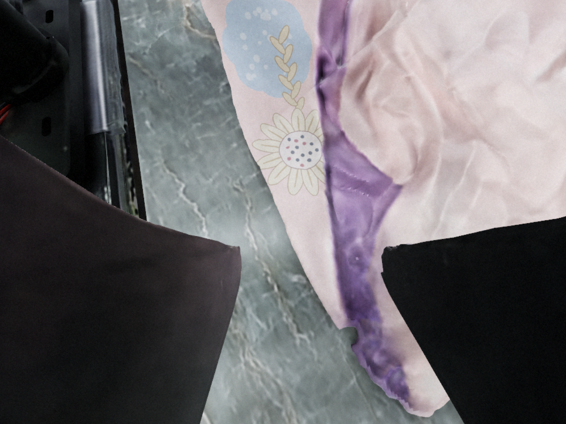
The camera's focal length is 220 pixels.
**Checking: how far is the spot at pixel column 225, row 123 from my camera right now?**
Looks like 17.2 cm.

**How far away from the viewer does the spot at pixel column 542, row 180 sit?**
Somewhere near 14.6 cm.

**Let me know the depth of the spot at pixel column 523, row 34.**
That's 18.4 cm.

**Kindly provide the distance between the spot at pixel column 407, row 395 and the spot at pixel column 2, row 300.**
That's roughly 16.0 cm.

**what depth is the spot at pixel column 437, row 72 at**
Roughly 16.9 cm.

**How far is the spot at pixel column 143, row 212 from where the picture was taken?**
About 23.3 cm from the camera.

